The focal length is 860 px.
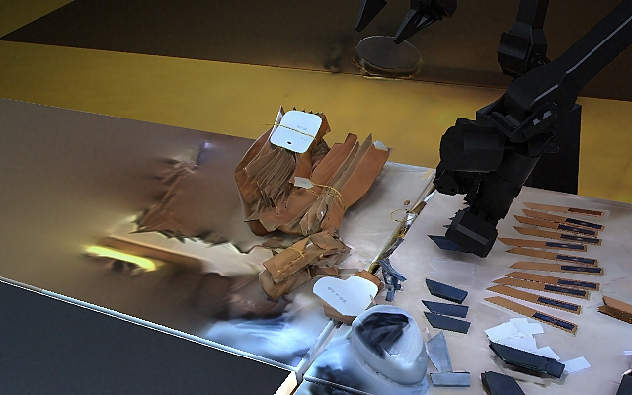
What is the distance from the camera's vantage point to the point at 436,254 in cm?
128.8

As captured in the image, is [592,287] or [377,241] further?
[377,241]

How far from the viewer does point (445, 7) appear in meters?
1.277

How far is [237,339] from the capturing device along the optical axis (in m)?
1.179

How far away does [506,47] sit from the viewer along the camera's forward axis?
157.1 cm

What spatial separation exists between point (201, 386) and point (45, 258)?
44.4cm

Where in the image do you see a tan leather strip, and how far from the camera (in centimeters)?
[534, 215], 134.0 centimeters

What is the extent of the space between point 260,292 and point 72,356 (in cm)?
27.7

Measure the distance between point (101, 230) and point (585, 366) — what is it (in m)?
0.817

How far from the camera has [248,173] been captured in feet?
4.515

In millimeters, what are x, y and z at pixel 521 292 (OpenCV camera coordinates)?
(284, 132, 1187)

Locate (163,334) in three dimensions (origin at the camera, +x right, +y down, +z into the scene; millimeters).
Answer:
(-214, 192, 1207)

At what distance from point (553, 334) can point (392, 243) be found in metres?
0.315

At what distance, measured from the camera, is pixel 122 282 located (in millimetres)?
1322

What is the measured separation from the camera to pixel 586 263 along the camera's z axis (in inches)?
48.22

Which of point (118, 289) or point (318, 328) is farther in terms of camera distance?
point (118, 289)

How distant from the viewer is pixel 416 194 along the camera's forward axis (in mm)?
1437

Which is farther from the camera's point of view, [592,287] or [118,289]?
[118,289]
